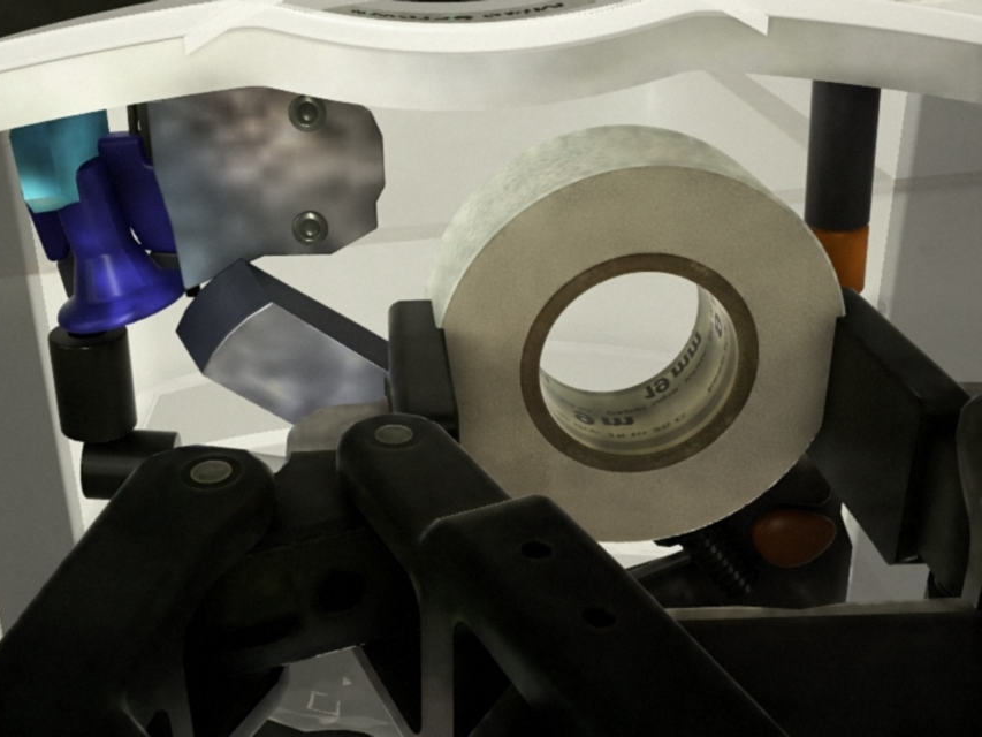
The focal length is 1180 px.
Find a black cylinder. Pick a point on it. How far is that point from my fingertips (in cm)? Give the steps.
Where the fingertips would meet: at (612, 348), depth ≈ 16.9 cm
Black cylinder: at (98, 405), depth ≈ 19.8 cm
Forward = object depth - fingertip depth = 19.8 - 16.9 = 2.9 cm
Right of the fingertips ≈ -8.1 cm
Down from the fingertips ≈ 0.9 cm
Distance = √(forward² + right² + down²) = √(2.9² + (-8.1)² + 0.9²) = 8.7 cm
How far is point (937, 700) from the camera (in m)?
0.086
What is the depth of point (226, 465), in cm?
11.5
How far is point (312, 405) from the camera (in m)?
0.195
